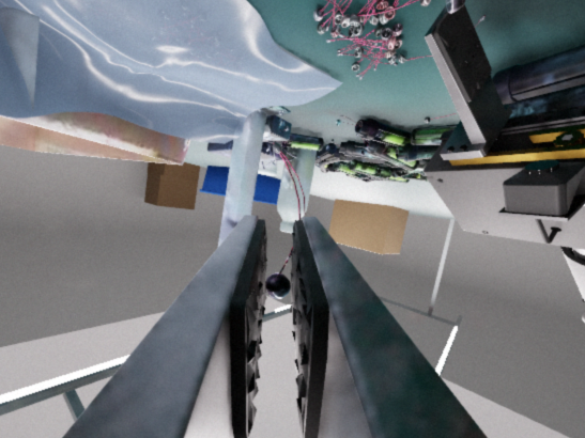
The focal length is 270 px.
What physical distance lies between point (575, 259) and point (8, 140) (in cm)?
84.0

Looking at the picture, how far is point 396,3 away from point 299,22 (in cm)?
7.2

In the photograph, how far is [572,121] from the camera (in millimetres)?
157

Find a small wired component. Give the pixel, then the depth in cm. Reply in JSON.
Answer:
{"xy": [275, 281], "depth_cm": 7.6}

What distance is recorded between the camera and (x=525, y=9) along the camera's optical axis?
0.585ft

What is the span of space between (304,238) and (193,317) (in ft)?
0.110

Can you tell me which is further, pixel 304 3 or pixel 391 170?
pixel 391 170

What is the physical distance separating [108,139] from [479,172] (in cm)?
34.5

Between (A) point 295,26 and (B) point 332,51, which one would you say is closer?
(A) point 295,26

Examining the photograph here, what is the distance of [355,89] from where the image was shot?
31.2cm

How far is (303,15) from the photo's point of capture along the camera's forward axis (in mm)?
208

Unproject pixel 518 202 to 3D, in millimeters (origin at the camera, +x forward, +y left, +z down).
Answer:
(144, -114, -8)

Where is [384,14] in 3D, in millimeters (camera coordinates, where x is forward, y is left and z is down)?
(187, -59, -133)

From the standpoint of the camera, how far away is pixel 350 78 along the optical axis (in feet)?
0.951

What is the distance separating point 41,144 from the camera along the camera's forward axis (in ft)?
1.753

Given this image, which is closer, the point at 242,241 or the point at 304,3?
the point at 242,241

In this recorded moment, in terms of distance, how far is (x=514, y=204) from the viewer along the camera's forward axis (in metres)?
0.146

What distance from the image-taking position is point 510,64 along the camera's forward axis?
0.233 m
